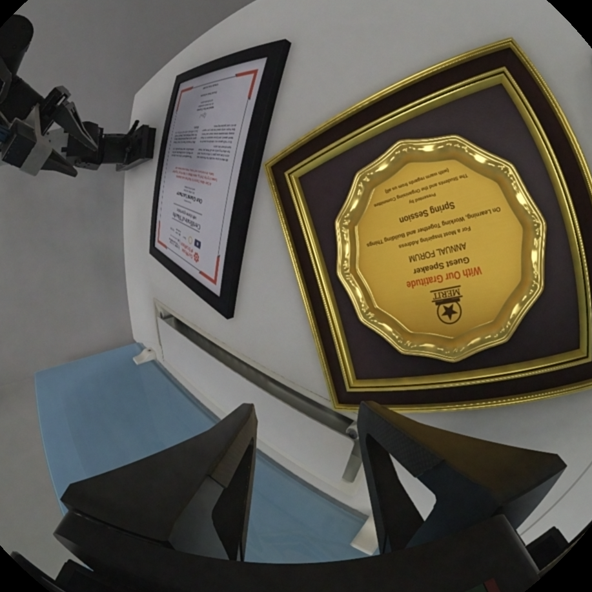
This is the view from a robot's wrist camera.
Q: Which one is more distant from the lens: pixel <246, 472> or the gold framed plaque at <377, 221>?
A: The gold framed plaque at <377, 221>.
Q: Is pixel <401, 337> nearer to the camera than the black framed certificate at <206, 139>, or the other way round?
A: Pixel <401, 337>.
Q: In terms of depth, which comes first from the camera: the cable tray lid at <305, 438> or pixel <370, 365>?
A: Pixel <370, 365>.
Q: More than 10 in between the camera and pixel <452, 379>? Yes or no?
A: No.
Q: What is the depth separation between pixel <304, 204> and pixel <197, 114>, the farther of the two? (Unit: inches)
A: 3.0 in.
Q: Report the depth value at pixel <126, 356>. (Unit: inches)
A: 21.2 in.
